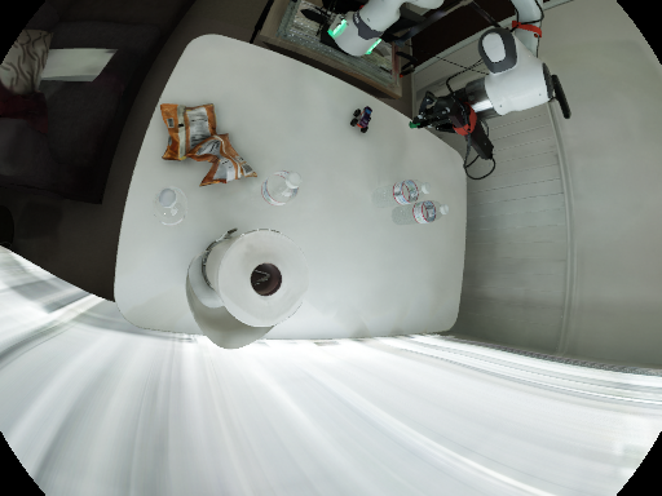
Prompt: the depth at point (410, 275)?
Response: 85.1 centimeters.

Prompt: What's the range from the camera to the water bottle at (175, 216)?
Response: 36.1 centimeters.

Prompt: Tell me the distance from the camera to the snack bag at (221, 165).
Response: 49.1 centimeters.

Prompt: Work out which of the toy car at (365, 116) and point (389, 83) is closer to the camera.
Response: The toy car at (365, 116).

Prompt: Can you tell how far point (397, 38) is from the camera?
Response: 84.8 centimeters.

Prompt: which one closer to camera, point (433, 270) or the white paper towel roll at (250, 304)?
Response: The white paper towel roll at (250, 304).

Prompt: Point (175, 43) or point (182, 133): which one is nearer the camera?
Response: Point (182, 133).

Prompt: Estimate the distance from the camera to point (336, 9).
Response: 73.8 centimeters.

